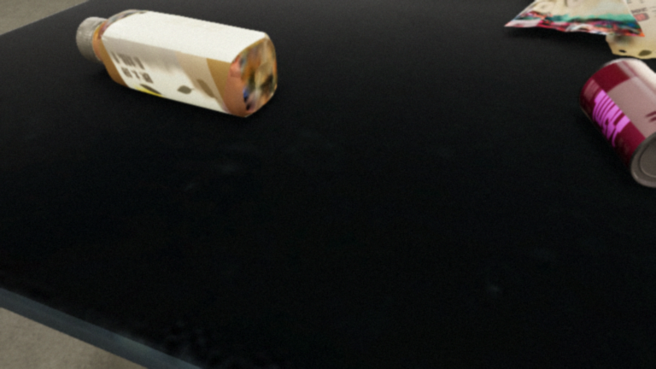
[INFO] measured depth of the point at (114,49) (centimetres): 35.2
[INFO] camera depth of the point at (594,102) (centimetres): 31.4
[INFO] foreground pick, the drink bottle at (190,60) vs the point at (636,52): drink bottle at (190,60)
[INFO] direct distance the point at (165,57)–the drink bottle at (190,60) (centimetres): 2.5
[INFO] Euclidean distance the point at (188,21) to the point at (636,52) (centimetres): 44.2
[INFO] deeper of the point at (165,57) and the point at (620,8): point at (620,8)
